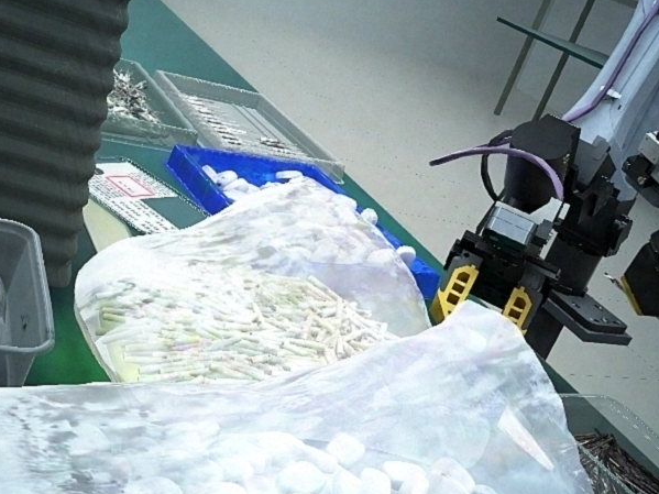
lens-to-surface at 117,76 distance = 1.231 meters
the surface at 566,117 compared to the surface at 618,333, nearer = the surface at 566,117
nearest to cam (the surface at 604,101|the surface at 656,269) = the surface at 656,269
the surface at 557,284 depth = 1.073 meters
